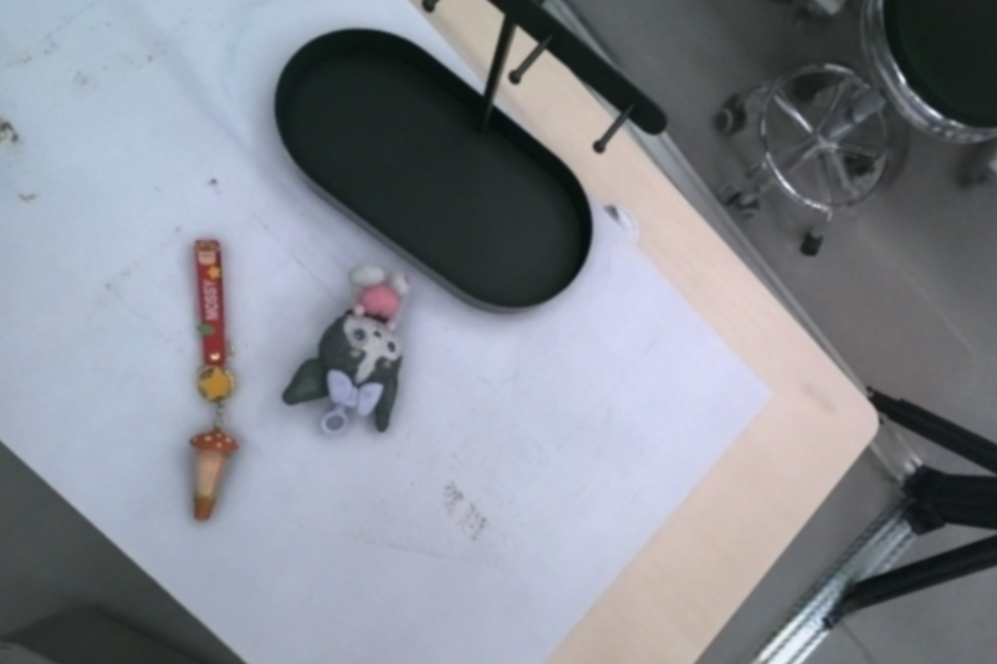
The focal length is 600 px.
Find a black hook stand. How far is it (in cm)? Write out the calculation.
Pixel: (425, 151)
Opposite edges: (339, 29), (591, 216)
Size in the image = sqrt((591 - 339)^2 + (216 - 29)^2) = 314 px
Physical size: about 26.6 cm
Distance from the camera = focal length * physical size / size in the image = 600 * 26.6 / 314 = 50.8 cm
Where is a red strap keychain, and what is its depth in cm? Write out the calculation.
Pixel: (211, 453)
Opposite edges: (203, 240), (217, 496)
Size in the image = sqrt((217 - 203)^2 + (496 - 240)^2) = 256 px
Physical size: about 20.4 cm
Distance from the camera = focal length * physical size / size in the image = 600 * 20.4 / 256 = 47.8 cm
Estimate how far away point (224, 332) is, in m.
0.491
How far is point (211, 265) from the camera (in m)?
0.484
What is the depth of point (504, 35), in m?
0.404
